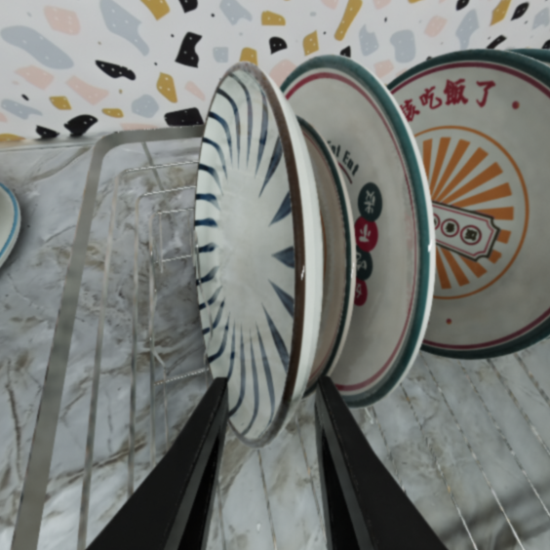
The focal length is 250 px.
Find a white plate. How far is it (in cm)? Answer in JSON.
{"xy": [246, 293], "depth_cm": 15.1}
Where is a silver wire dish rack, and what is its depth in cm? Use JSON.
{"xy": [47, 416], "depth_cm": 11.1}
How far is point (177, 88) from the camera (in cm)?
37.1
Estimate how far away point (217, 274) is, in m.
0.22
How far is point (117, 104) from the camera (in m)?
0.37
